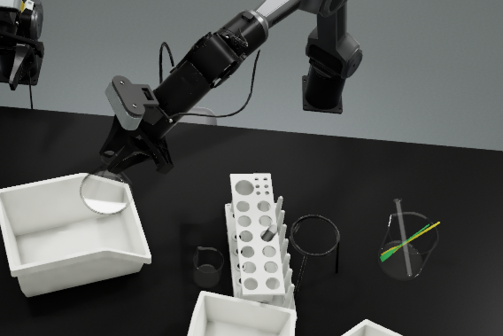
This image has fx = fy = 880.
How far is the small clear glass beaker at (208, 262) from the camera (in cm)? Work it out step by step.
Physical span ≈ 6.9 cm
Opposite edges: (208, 247), (208, 288)
Apparent span = 288 - 247 = 41 px
Depth = focal length · physical span / apparent span = 880 · 6.9 / 41 = 148.1 cm
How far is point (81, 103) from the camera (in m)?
2.620
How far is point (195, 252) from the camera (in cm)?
151.9
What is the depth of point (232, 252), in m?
1.520
